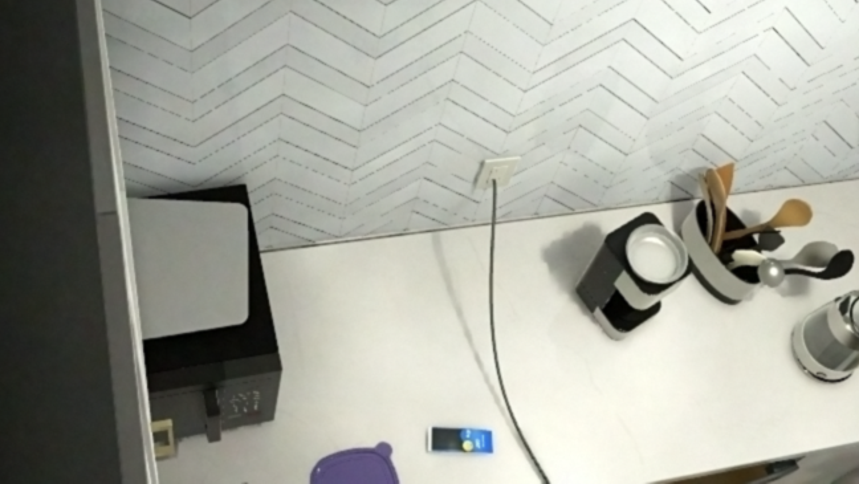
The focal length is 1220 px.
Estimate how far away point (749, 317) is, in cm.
275.2
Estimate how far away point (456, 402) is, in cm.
251.3
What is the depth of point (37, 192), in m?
1.163
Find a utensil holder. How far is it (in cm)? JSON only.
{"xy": [727, 239], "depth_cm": 274.9}
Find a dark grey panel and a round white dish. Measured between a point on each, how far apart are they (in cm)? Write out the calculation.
Dark grey panel: pixel (127, 410), depth ≈ 108.5 cm
Round white dish: pixel (648, 249), depth ≈ 247.5 cm
Offset across the image ≈ 62.8 cm
Depth offset = 247.5 − 108.5 = 139.0 cm
Total distance = √(offset across the image² + depth offset²) = √(62.8² + 139.0²) = 152.5 cm
